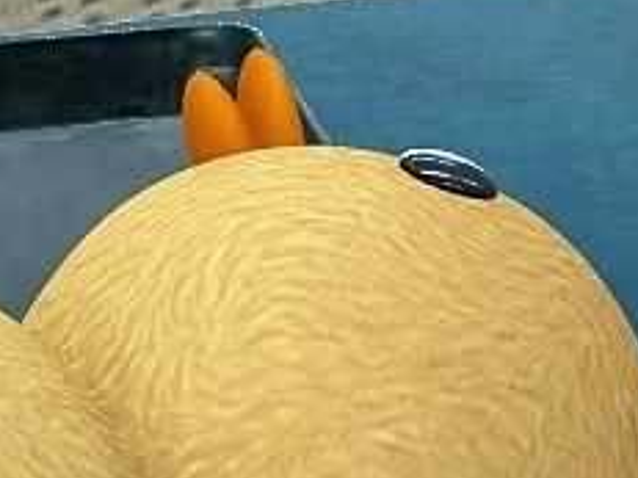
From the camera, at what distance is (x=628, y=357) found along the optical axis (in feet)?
0.785

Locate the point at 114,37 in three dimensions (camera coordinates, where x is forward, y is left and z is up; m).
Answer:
(0.554, 0.063, 0.062)

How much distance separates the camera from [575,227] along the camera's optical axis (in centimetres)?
46.8

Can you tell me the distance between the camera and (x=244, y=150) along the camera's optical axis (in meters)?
0.261

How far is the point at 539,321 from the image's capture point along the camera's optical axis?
8.95 inches

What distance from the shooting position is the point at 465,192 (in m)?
0.241

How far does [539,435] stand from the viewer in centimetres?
22.0

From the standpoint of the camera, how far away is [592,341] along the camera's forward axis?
0.233 metres

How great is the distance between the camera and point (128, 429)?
8.88 inches

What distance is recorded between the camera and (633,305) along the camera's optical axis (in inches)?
16.56
